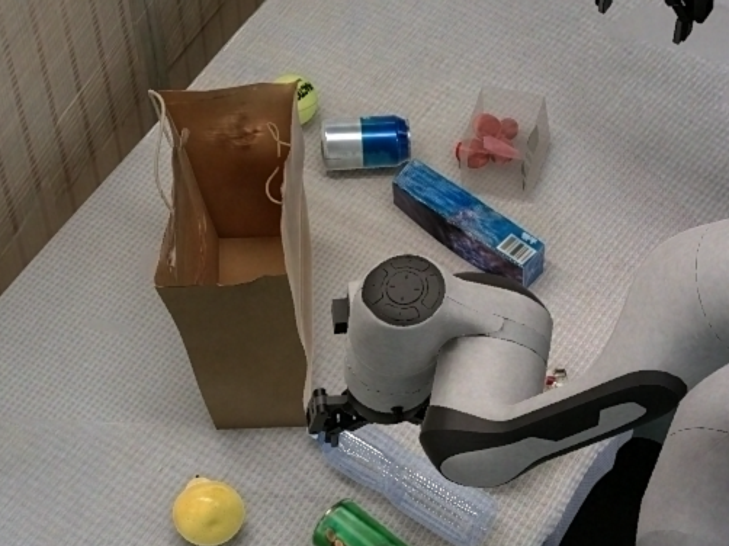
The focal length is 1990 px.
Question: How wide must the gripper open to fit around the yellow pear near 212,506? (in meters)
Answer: 0.07

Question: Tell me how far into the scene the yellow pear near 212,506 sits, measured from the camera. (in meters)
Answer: 2.12

